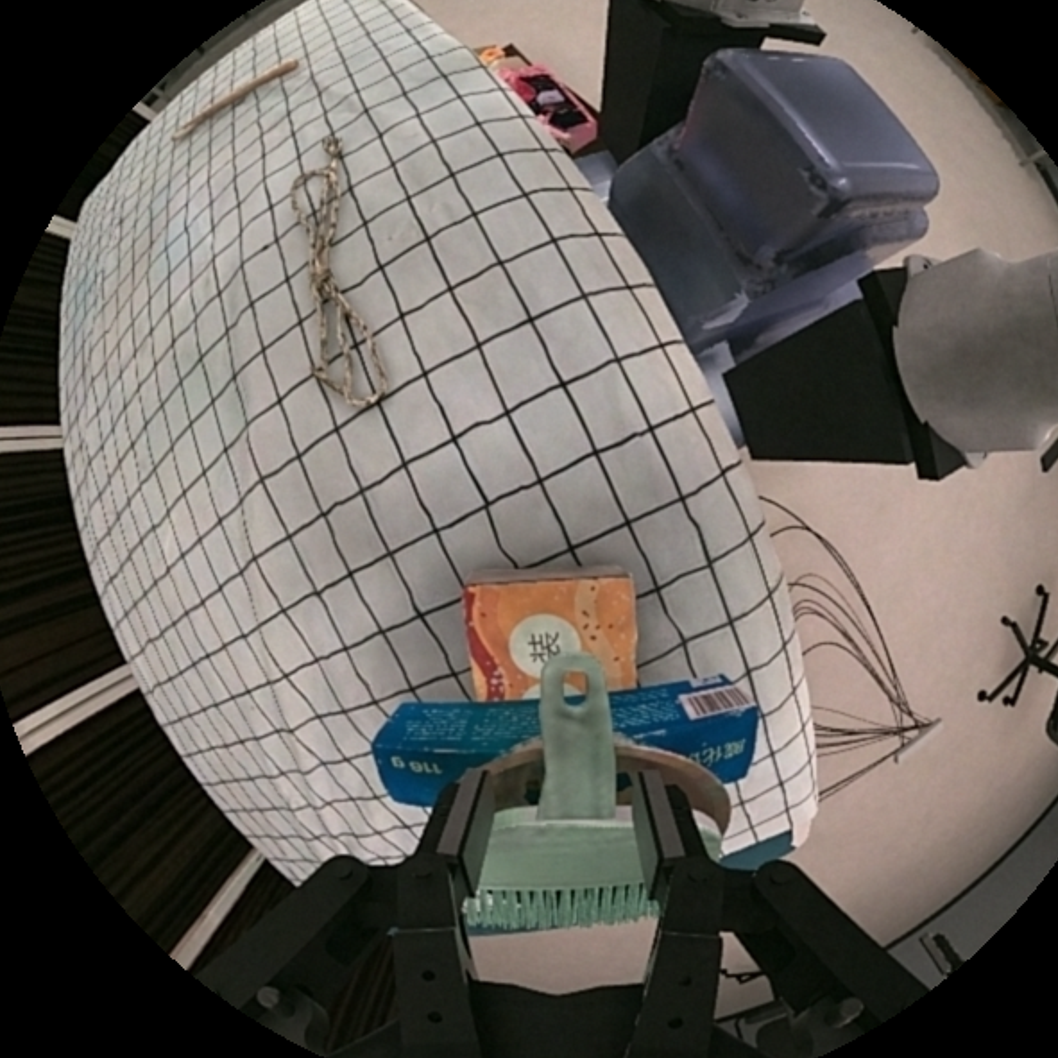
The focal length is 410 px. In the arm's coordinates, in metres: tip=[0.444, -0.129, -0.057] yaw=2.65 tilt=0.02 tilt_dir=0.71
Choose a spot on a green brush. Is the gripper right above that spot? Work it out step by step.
Green brush: at (534, 844)
Spot straight below the gripper: (563, 774)
Gap right in the image ≈ -0.011 m
Gap up in the image ≈ -0.038 m
Image right, in the arm's axes = (cos(yaw), sin(yaw)) = (cos(2.65), sin(2.65)) = (-0.882, 0.472)
Image up, in the arm's axes = (-sin(yaw), cos(yaw)) = (-0.472, -0.882)
Move = gap right * image right + gap up * image up = -0.011 * (-0.882, 0.472) + (-0.038) * (-0.472, -0.882) = (0.028, 0.028) m
Goal = tip + move = (0.444, -0.129) + (0.028, 0.028) = (0.472, -0.101) m
Length of the move = sqrt(0.028^2 + 0.028^2) = 0.040 m
Lined up (within 0.02 m)? 0.040 >= 0.02, so no
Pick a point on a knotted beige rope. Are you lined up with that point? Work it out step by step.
Knotted beige rope: at (317, 264)
Spot straight below the gripper: (563, 774)
Gap right in the image ≈ -0.189 m
Gap up in the image ≈ 0.255 m
Image right, in the arm's axes = (cos(yaw), sin(yaw)) = (cos(2.65), sin(2.65)) = (-0.882, 0.472)
Image up, in the arm's axes = (-sin(yaw), cos(yaw)) = (-0.472, -0.882)
Move = gap right * image right + gap up * image up = -0.189 * (-0.882, 0.472) + 0.255 * (-0.472, -0.882) = (0.046, -0.314) m
Goal = tip + move = (0.444, -0.129) + (0.046, -0.314) = (0.490, -0.443) m
Length of the move = sqrt(0.046^2 + (-0.314)^2) = 0.317 m
Lined up (within 0.02 m)? 0.317 >= 0.02, so no
